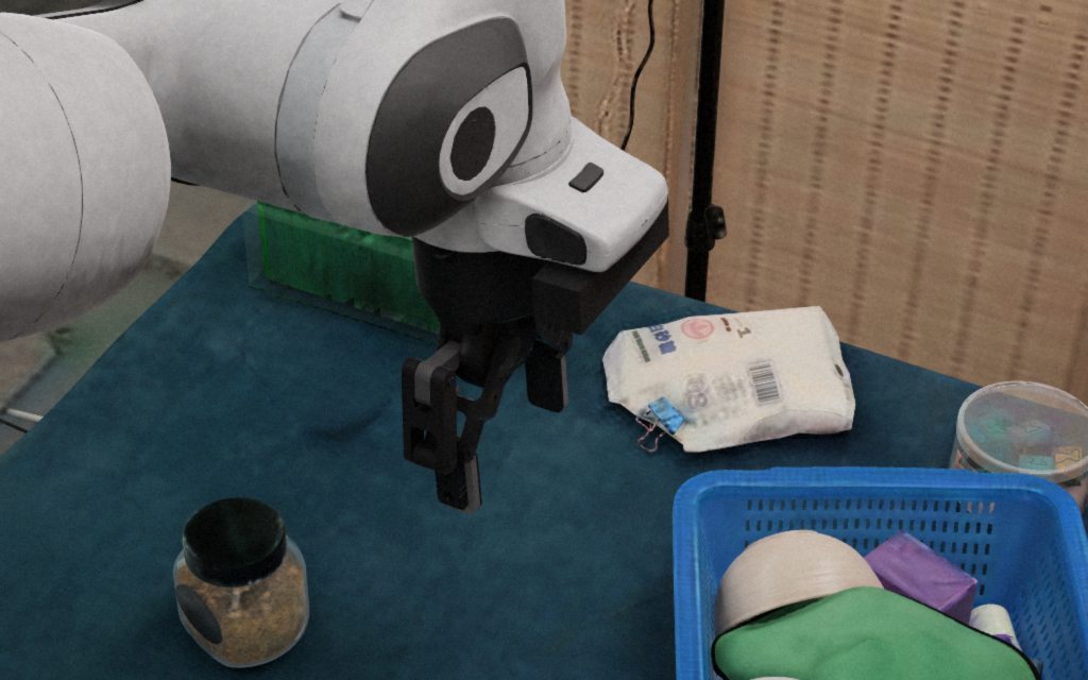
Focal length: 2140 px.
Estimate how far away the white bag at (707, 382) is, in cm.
168.1
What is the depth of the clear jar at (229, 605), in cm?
147.0
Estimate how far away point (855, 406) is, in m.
1.638
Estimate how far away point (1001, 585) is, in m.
1.452
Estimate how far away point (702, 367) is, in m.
1.619
